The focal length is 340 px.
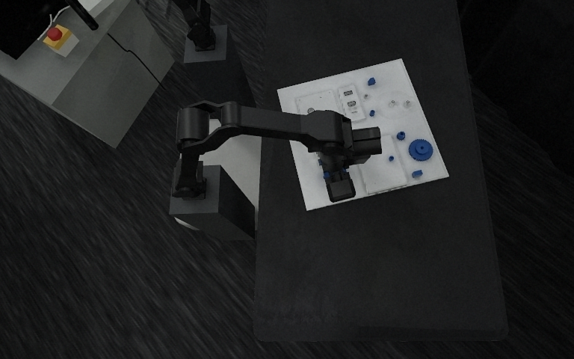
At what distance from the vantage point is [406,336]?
0.785 m

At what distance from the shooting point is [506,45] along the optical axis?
1.475m

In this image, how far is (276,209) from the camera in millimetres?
911

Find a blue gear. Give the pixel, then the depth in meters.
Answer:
[421,150], 0.893 meters

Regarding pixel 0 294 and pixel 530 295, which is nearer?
pixel 530 295

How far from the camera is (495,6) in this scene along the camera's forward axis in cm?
144.8

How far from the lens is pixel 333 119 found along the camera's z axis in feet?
2.050

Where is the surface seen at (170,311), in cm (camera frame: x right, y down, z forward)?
(-54.7, 61.7, 157.8)

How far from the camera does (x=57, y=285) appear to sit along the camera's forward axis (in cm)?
167.2

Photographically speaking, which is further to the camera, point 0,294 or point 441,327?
point 0,294

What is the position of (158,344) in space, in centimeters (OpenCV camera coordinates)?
(-58.8, 75.1, 153.8)

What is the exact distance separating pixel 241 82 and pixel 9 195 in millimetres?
1533

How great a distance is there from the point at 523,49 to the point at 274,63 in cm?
111.1

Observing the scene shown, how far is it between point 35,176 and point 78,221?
405mm

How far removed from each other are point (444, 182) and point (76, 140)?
6.331 feet

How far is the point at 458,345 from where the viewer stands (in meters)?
1.416

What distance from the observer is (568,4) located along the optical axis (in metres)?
1.175

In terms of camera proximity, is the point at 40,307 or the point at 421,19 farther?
the point at 40,307
